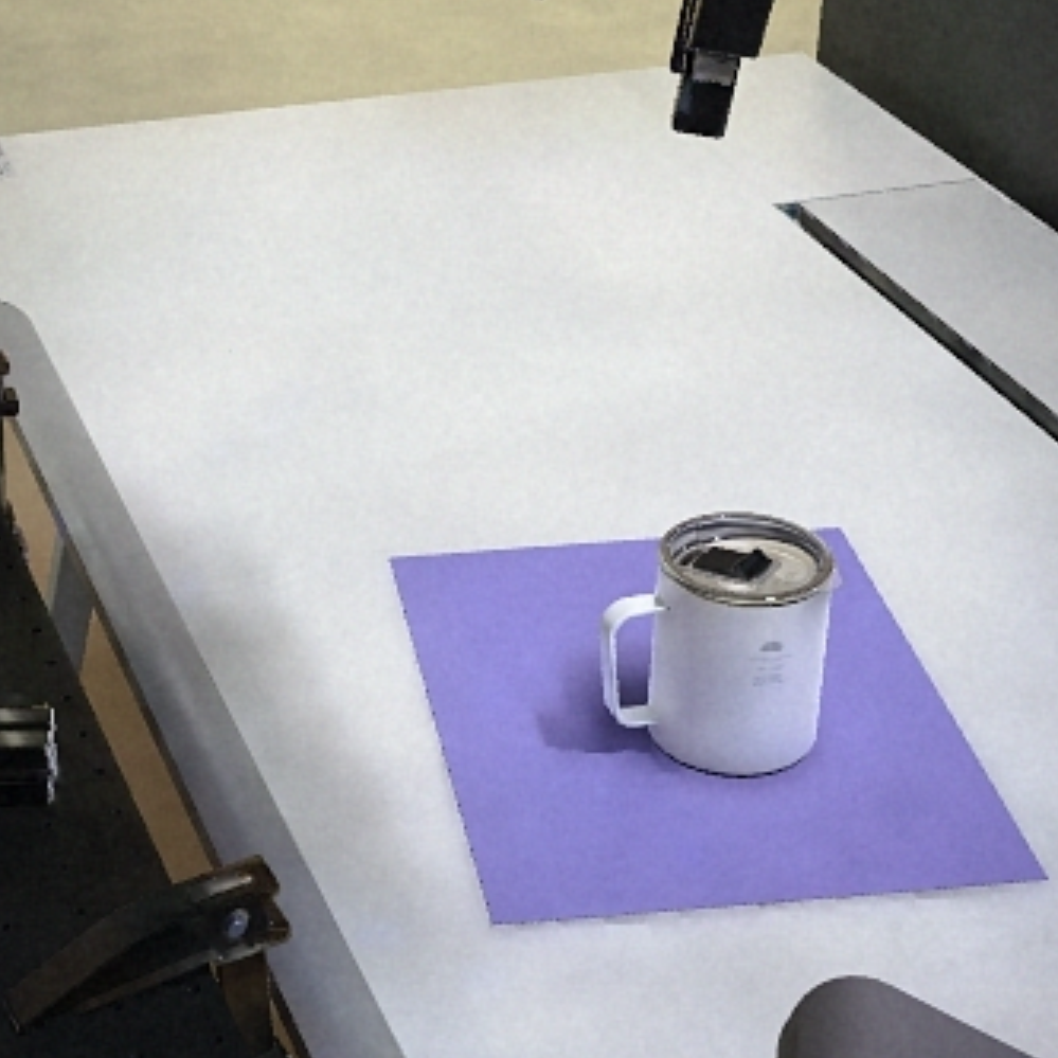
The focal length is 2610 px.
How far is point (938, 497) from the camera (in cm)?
153.1
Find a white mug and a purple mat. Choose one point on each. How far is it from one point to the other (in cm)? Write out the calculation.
White mug: pixel (722, 678), depth ≈ 124.3 cm
Purple mat: pixel (554, 738), depth ≈ 129.7 cm
Gap in the image plane ≈ 8.5 cm
Depth gap = 129.7 − 124.3 = 5.4 cm
Distance = √(gap in the image plane² + depth gap²) = √(8.5² + 5.4²) = 10.1 cm
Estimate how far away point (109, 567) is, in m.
1.450
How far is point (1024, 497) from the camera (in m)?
1.532
